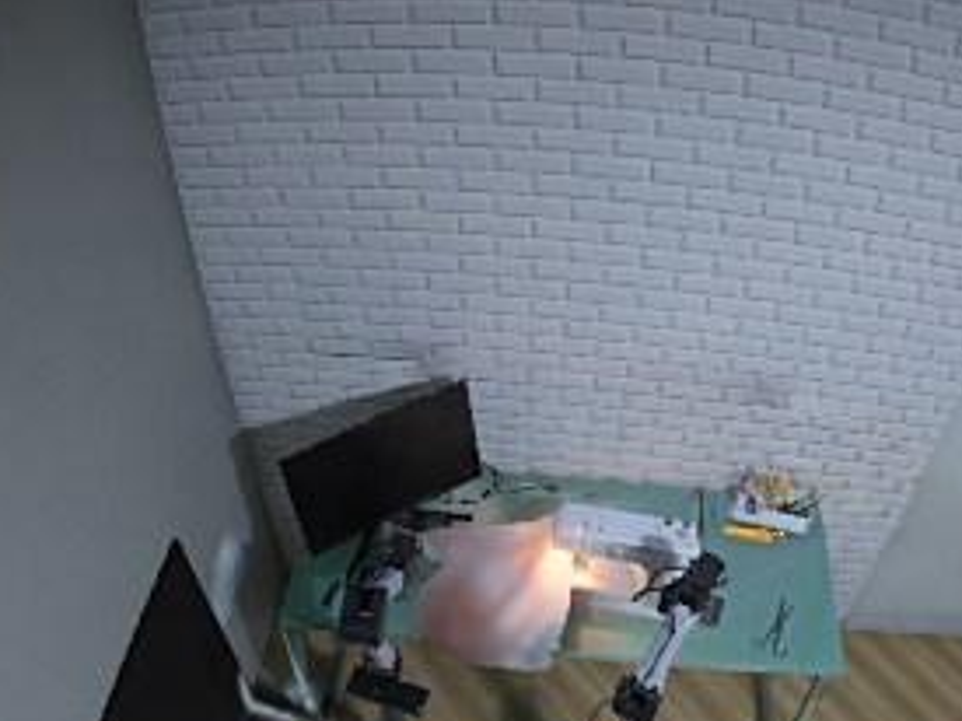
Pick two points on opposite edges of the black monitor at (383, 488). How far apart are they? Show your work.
Real size ≈ 54.3 cm
Edges: (301, 525), (478, 447)
Apparent size = √((478 − 301)² + (525 − 447)²) = 193 px
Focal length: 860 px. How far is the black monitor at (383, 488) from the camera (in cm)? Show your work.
Depth = focal length × real size ÷ apparent size = 860 × 54.3 ÷ 193 = 242.0 cm
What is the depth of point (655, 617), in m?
2.249
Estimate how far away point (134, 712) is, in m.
2.009
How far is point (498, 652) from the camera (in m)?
2.182
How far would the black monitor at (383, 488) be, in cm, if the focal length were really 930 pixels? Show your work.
Depth = focal length × real size ÷ apparent size = 930 × 54.3 ÷ 193 = 261.7 cm
